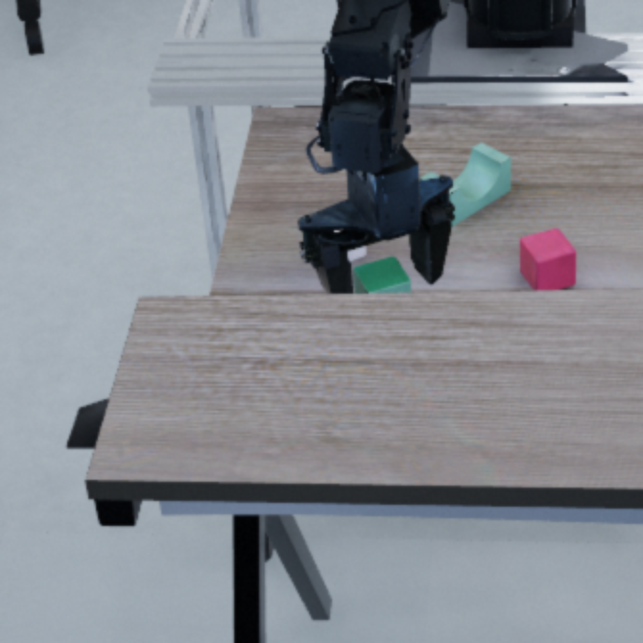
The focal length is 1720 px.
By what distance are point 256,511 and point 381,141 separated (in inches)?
9.09

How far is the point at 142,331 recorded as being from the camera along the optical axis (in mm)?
935

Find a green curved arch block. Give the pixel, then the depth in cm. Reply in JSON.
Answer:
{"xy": [473, 187], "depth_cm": 122.7}

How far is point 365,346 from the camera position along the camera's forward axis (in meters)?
0.911

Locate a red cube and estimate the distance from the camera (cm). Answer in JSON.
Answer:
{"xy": [547, 261], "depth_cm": 112.7}

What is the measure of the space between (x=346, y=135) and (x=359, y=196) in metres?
0.058

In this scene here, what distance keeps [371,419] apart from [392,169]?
0.605ft

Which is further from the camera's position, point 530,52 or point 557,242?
point 530,52

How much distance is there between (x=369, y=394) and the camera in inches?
34.68

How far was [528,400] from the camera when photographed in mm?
869

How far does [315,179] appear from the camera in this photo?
4.165ft

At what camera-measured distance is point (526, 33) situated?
4.503 feet

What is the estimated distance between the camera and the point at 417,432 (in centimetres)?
85.6

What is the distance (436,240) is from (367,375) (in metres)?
0.188

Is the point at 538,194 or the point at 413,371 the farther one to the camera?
the point at 538,194

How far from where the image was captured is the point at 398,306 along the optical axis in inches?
36.82

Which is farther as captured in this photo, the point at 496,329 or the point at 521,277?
the point at 521,277

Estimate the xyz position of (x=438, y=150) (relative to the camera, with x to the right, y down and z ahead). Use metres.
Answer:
(0.088, -0.129, 1.287)

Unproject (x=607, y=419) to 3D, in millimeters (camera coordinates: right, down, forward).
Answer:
(143, 49, 853)
